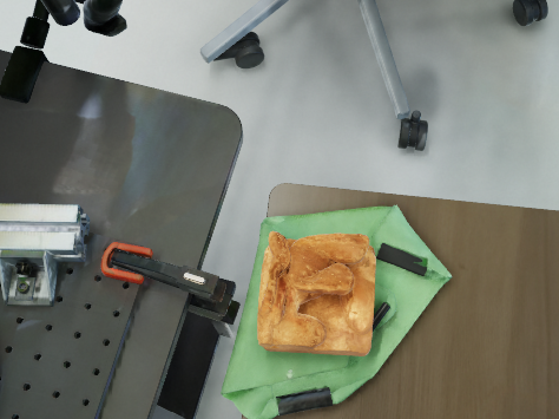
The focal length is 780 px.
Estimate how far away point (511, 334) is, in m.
0.753
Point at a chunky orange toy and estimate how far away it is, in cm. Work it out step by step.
Location: (320, 318)
Endpoints: (313, 353), (319, 235)
Size in the image = √((319 − 313)² + (353 − 235)²) = 118 px
Real size ≈ 10.7 cm
Depth = focal length × real size / size in the image = 780 × 10.7 / 118 = 70.7 cm
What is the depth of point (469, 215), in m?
0.789
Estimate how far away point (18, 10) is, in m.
1.648
